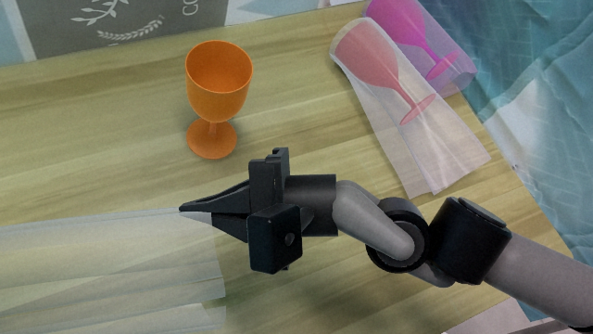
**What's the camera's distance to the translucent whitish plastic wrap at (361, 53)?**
77.3 centimeters

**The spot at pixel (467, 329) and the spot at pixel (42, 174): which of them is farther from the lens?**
The spot at pixel (467, 329)

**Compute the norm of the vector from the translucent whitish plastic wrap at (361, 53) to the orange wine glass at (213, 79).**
25.8 centimeters

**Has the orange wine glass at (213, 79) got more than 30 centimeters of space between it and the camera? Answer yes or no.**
Yes

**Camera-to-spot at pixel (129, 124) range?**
70.6 centimeters

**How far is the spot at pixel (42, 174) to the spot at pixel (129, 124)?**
13.6 centimeters

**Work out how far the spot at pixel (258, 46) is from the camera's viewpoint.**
83.0 centimeters

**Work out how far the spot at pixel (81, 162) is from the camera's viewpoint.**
66.3 centimeters

